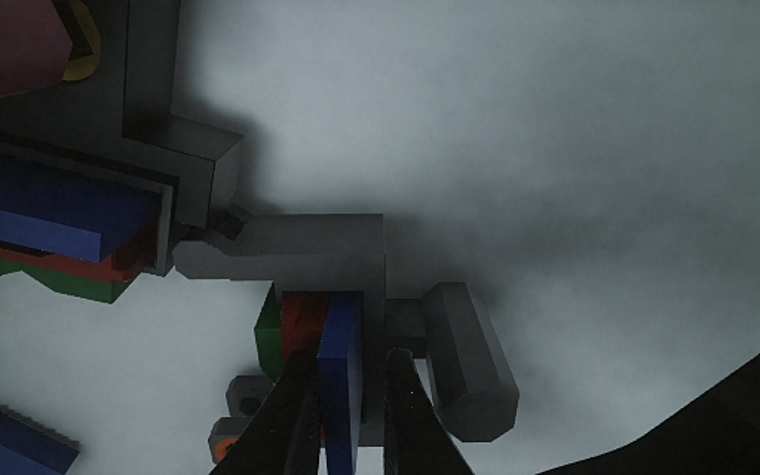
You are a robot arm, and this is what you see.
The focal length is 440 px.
**Figure out the distance from the fingertips to point (69, 134).
1: 93 millimeters
2: 55 millimeters**
1

**Is my end effector aligned on point (582, 248) inside 39 millimeters?
1: No
2: Yes**
1

**For this image, determine the depth of point (324, 284).
1: 64 millimeters
2: 237 millimeters
3: 456 millimeters
4: 123 millimeters**
4

**Point (582, 248): still ahead of the fingertips after they advance 30 millimeters in the direction they face?
1: Yes
2: No**
1

